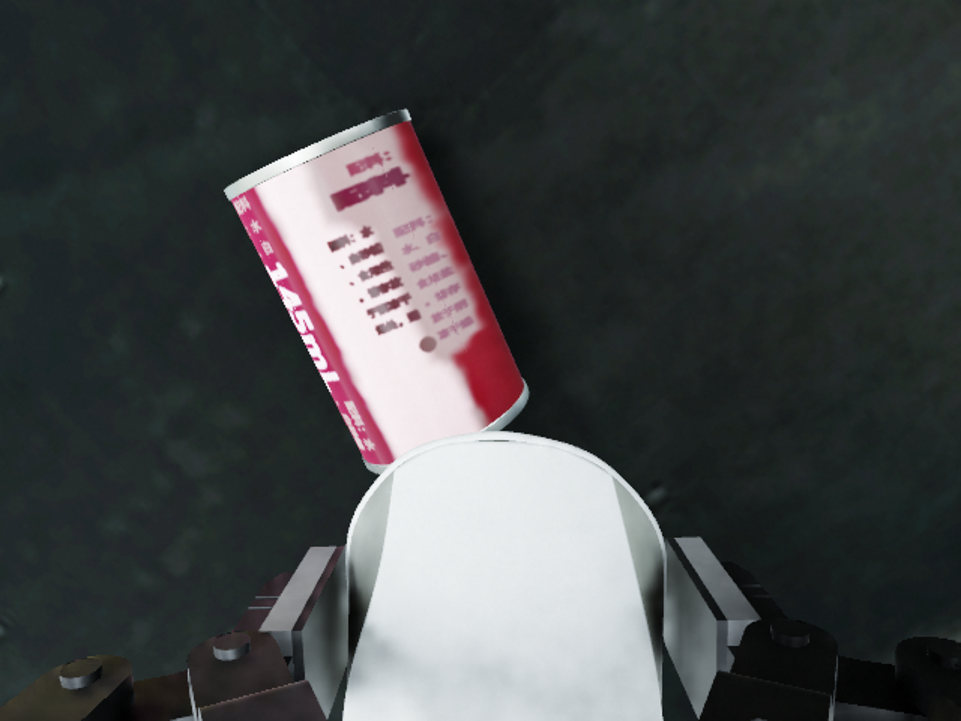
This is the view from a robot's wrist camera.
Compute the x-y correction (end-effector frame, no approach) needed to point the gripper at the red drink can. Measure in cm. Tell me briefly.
Move 3.3 cm left and 5.4 cm up.

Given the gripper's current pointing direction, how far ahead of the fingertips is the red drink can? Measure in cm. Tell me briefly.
Looks like 4.9 cm.

